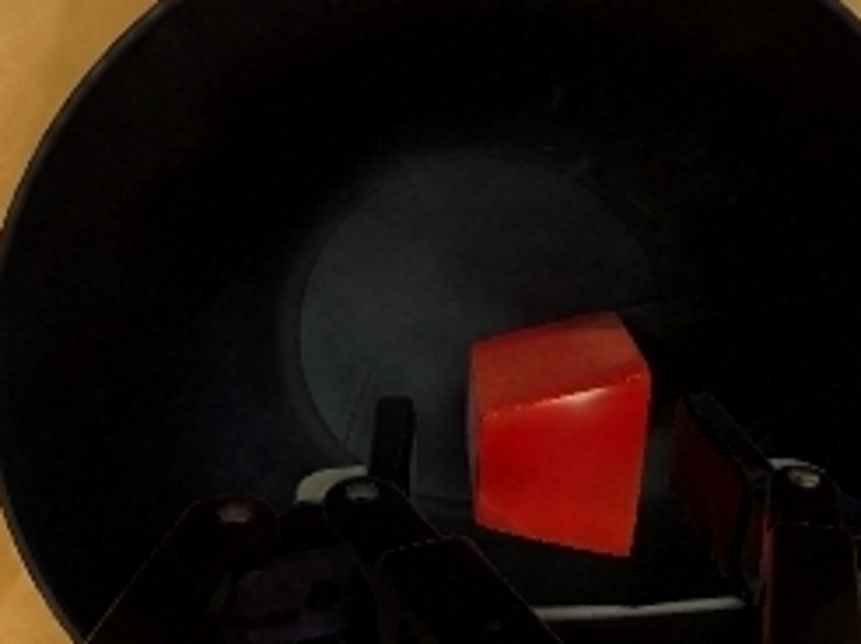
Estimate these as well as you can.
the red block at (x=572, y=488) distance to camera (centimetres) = 15.1
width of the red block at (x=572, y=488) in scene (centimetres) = 3.5
